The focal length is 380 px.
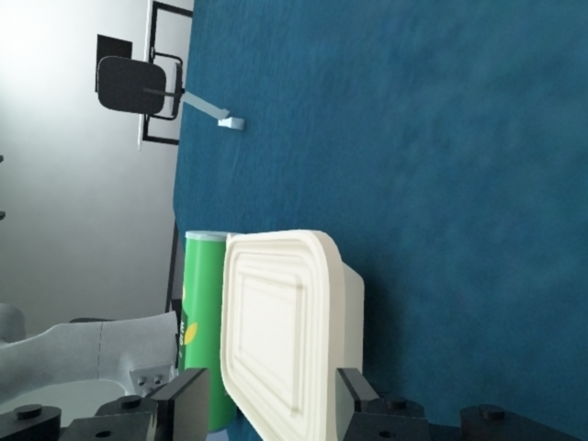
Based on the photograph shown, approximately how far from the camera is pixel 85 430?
0.058 metres

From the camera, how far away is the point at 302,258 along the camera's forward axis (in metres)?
0.202

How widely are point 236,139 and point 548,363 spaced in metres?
0.441

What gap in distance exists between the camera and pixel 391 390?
19.3cm

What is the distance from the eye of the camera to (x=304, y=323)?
0.641 ft

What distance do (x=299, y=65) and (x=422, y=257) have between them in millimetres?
217

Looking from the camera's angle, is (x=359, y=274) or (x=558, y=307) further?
(x=359, y=274)

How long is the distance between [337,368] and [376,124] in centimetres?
14.5

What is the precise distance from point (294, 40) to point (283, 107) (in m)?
0.058

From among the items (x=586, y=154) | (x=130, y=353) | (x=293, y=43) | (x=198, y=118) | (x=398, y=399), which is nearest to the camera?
(x=398, y=399)

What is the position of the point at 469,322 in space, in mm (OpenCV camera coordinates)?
(70, 41, 153)

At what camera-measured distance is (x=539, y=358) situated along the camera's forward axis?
0.127 m

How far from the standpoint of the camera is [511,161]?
0.460 ft

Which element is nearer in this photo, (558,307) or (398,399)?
(398,399)

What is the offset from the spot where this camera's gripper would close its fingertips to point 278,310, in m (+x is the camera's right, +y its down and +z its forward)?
(-0.002, -0.005, 0.104)

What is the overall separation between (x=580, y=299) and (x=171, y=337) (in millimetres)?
753

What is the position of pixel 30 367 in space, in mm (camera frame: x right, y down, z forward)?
(-454, 252, 657)

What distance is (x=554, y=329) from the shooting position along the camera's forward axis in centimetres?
12.3

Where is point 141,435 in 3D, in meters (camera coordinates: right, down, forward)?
(-0.022, 0.032, 0.056)

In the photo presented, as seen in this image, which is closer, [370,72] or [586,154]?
[586,154]

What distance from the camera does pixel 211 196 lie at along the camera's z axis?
630 mm

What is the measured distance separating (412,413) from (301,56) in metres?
0.304

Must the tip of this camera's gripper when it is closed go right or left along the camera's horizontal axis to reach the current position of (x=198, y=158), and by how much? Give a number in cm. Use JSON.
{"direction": "left", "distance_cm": 18.5}

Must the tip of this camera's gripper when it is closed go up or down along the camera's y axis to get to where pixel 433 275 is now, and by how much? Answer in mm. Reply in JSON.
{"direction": "up", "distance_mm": 34}

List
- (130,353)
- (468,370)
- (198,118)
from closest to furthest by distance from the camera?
1. (468,370)
2. (130,353)
3. (198,118)

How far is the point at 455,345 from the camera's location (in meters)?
0.158

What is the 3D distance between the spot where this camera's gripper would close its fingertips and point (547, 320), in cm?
9.4
